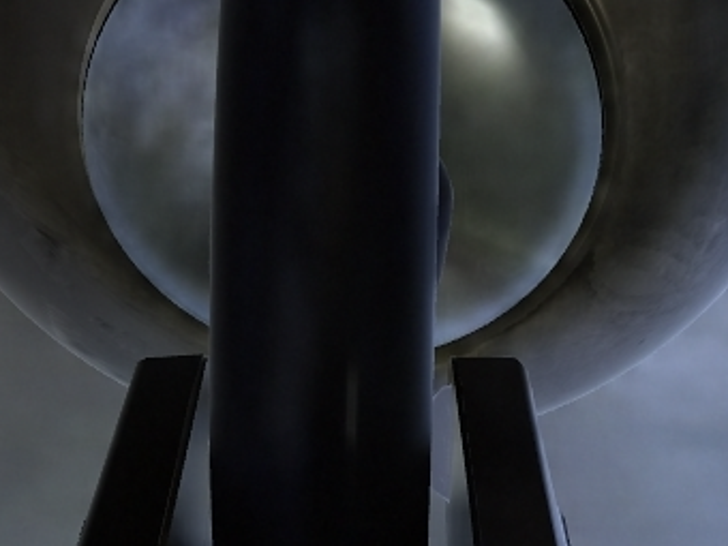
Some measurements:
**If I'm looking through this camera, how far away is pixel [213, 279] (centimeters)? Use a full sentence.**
The depth of pixel [213, 279] is 8.6 cm.

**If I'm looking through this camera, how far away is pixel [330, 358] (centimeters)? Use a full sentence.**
The depth of pixel [330, 358] is 8.1 cm.

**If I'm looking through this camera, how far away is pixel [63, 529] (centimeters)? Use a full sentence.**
The depth of pixel [63, 529] is 27.6 cm.

